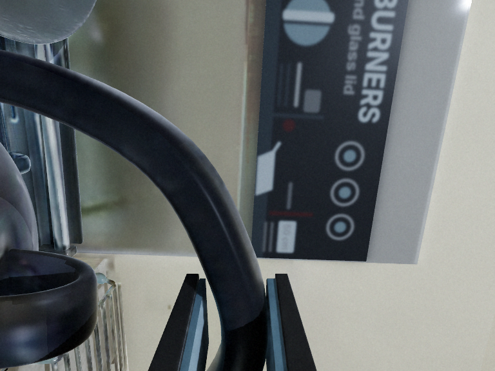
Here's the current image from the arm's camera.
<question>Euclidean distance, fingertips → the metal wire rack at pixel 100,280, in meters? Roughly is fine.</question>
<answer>Approximately 0.36 m</answer>
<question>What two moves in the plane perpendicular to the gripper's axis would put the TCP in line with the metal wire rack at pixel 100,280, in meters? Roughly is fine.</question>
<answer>Left: 0.18 m / down: 0.18 m</answer>
